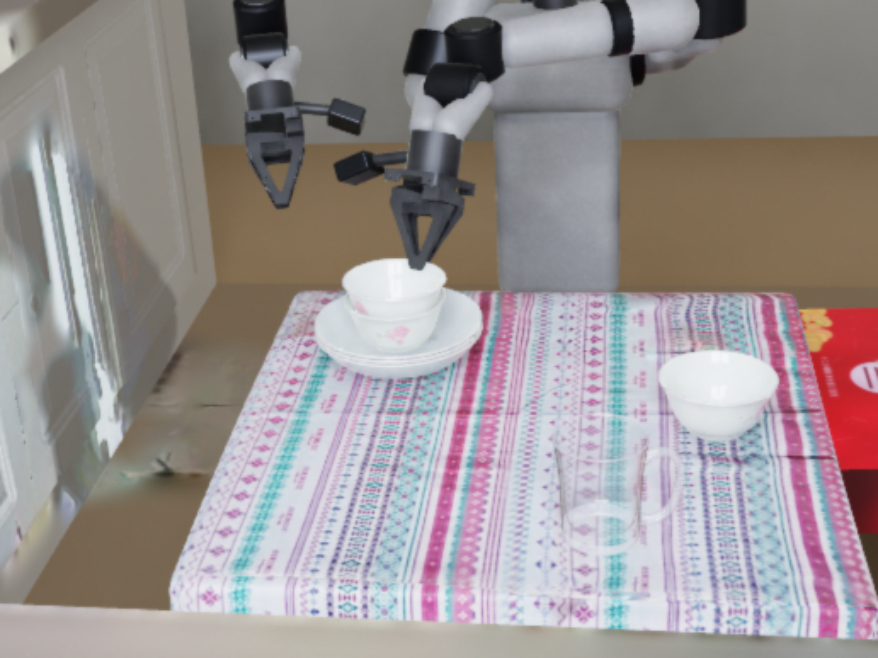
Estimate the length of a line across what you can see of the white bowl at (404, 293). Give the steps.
Physical size ≈ 10.0 cm
Opposite edges: (343, 288), (440, 288)
Apparent size = 440 − 343 = 97 px
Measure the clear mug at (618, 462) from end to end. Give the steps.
Physical size ≈ 11.2 cm
Opposite edges: (613, 413), (628, 549)
Apparent size = √((628 − 613)² + (549 − 413)²) = 137 px
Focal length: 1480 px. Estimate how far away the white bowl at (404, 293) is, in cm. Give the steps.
Distance = focal length × physical size ÷ apparent size = 1480 × 10.0 ÷ 97 = 152.6 cm
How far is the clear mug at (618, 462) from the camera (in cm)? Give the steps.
Distance = focal length × physical size ÷ apparent size = 1480 × 11.2 ÷ 137 = 121.0 cm
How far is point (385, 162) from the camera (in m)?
1.598
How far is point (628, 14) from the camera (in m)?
1.614
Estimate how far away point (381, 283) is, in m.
1.586
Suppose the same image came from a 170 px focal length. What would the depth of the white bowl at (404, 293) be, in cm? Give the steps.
Distance = focal length × physical size ÷ apparent size = 170 × 10.0 ÷ 97 = 17.5 cm
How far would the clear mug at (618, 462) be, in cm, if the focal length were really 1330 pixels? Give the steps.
Distance = focal length × physical size ÷ apparent size = 1330 × 11.2 ÷ 137 = 108.7 cm
